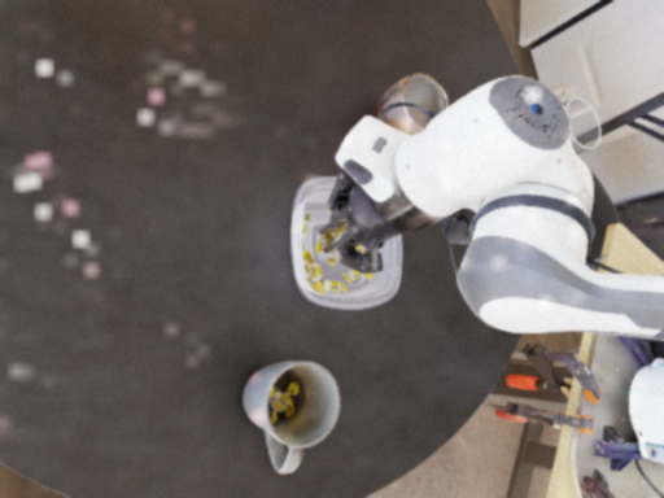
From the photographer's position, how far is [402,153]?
1.507 ft

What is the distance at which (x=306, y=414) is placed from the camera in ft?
1.909

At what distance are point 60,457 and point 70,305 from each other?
154 mm

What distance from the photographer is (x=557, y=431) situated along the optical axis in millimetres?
1953

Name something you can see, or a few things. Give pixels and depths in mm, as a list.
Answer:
- sweet (278, 400): 574 mm
- mug (308, 423): 564 mm

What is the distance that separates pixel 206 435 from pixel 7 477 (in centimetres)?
80.0

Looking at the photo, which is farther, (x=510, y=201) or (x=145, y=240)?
(x=145, y=240)

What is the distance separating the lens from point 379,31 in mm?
799

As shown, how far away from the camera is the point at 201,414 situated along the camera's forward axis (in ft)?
1.862

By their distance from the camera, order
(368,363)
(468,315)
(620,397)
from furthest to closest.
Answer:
(620,397) → (468,315) → (368,363)

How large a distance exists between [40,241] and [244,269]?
0.227 metres

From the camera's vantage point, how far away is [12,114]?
0.520 metres

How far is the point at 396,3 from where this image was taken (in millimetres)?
828

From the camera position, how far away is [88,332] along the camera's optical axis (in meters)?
0.523

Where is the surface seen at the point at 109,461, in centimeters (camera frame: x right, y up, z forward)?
(-23.7, -22.6, 51.4)

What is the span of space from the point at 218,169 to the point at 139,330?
8.73 inches

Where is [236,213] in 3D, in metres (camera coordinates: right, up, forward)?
(-0.124, 0.046, 0.628)

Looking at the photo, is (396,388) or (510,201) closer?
(510,201)
